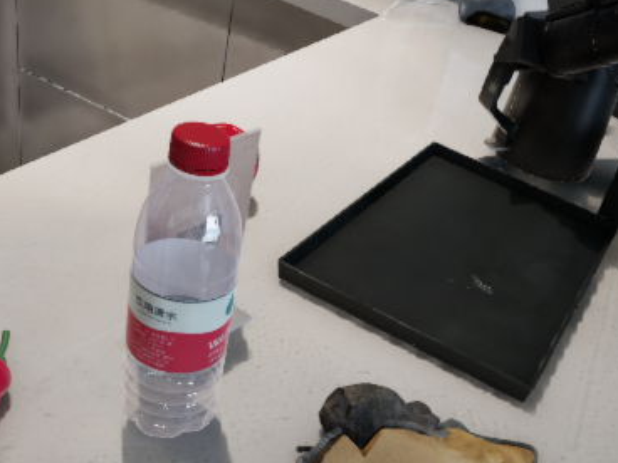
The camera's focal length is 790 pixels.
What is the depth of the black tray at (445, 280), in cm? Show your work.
Real size: about 24.2 cm
Edges: (352, 202), (573, 315)
Size in pixels = sqrt((573 - 352)^2 + (315 - 202)^2) = 248 px
Distance from the camera = focal length * real size / size in pixels = 790 * 24.2 / 248 = 77.1 cm
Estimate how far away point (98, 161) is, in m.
0.76
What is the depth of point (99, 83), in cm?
168.2
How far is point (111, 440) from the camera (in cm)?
50.3
